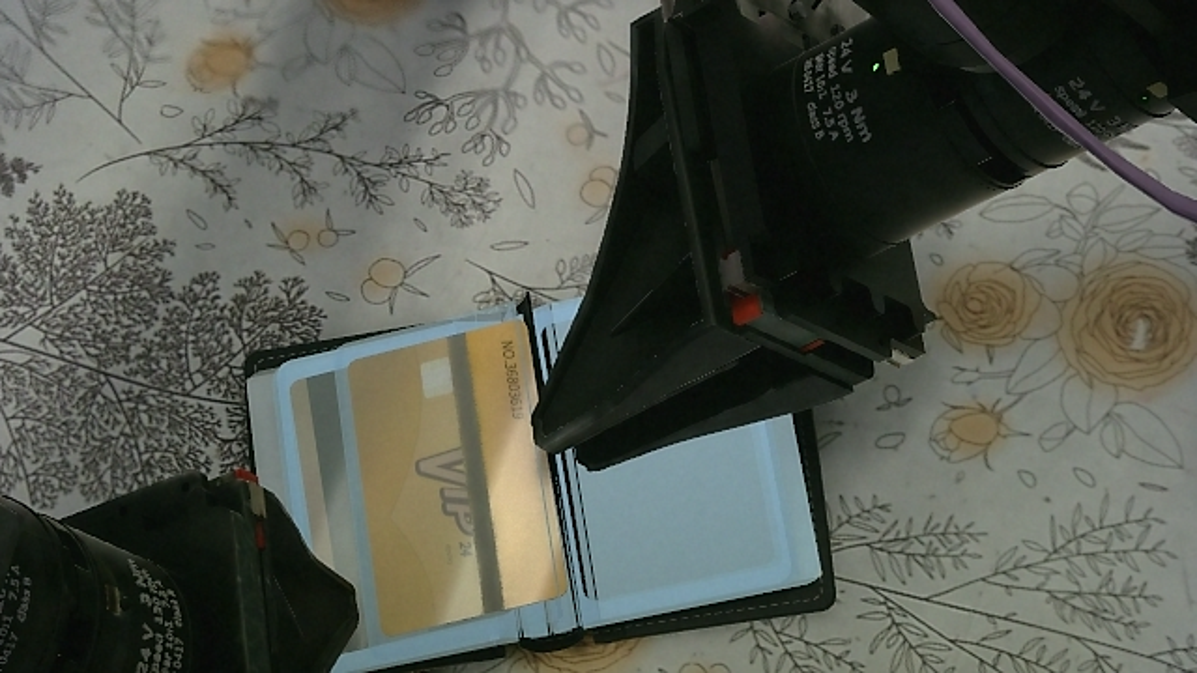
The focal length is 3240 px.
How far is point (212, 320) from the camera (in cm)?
96.0
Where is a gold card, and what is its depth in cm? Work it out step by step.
Location: (490, 387)
Edge pixels: (484, 468), (536, 460)
Apparent span = √((536 − 484)² + (468 − 460)²) = 53 px
Physical span ≈ 1.5 cm
Depth = focal length × physical span / apparent span = 3240 × 1.5 / 53 = 91.7 cm
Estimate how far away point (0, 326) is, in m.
0.971
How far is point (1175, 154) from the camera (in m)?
0.927
